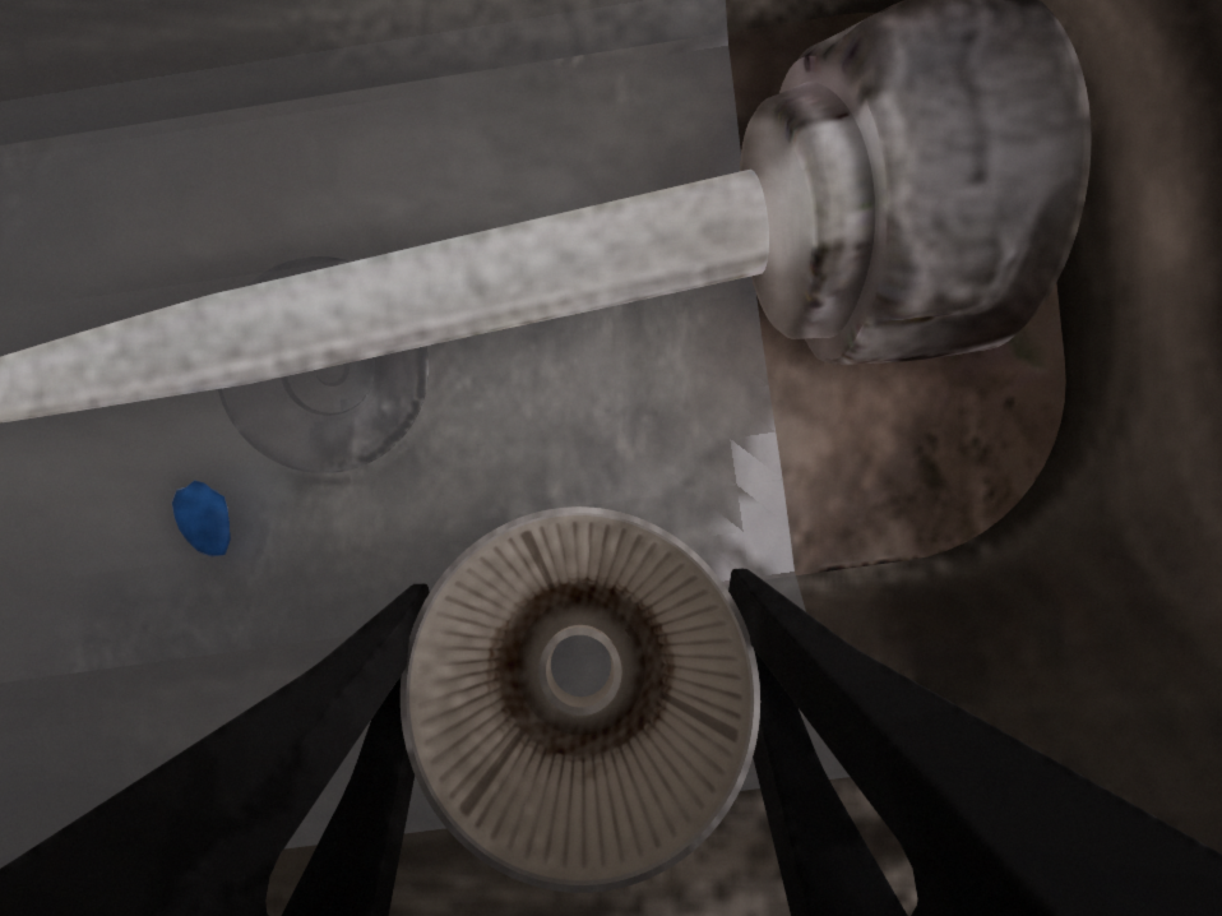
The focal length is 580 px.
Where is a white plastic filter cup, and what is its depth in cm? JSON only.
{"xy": [603, 815], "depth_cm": 10.9}
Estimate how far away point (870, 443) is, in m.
0.18
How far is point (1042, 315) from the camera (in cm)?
17.7
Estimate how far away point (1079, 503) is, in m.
0.17
